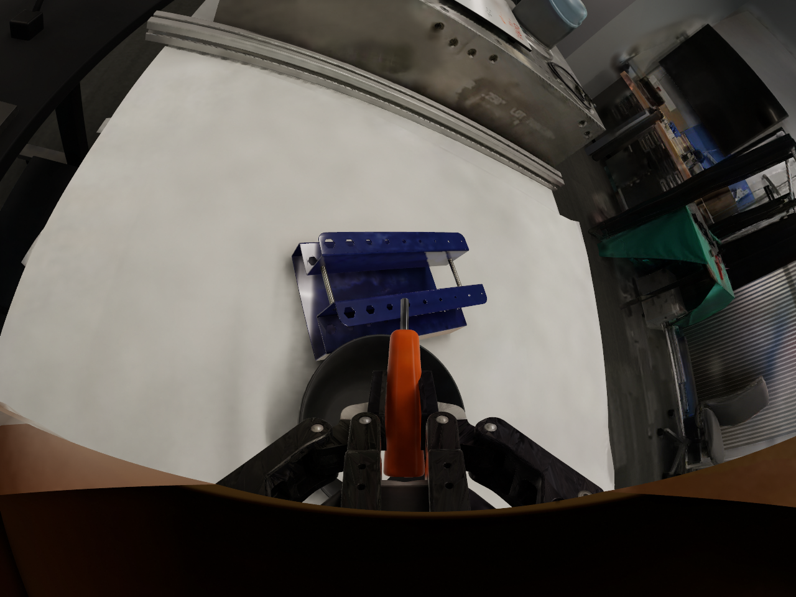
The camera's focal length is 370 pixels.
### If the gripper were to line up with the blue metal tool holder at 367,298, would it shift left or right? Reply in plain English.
To bring the tool in line with the blue metal tool holder at 367,298, nudge it left.

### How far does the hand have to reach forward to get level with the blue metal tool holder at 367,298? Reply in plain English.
Depth-wise, along the approach, the blue metal tool holder at 367,298 lies in front of the fingers by 16.0 cm.

